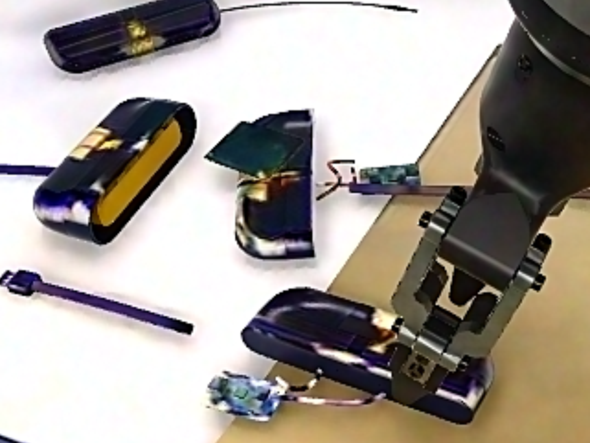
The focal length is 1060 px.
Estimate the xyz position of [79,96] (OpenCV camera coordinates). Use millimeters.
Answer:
(-118, -69, 611)

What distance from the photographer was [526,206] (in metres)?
0.308

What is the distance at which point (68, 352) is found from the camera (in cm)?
47.2

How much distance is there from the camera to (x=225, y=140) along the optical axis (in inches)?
21.35

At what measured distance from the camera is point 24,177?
563 millimetres

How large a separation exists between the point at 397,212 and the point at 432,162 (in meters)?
0.040

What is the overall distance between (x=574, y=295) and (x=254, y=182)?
0.164m

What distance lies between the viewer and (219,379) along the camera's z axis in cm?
43.3

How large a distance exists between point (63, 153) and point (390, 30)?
0.200 meters

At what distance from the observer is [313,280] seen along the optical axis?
0.485 meters

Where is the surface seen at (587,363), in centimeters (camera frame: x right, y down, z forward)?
(12.1, 5.9, 42.6)

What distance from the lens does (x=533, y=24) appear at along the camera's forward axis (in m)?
0.264

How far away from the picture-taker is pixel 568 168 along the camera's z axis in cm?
30.0

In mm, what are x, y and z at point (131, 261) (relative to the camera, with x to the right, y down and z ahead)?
(-75, 19, 508)

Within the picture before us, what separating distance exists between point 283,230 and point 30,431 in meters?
0.137

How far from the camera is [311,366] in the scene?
1.430 ft

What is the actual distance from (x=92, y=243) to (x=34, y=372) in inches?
2.81
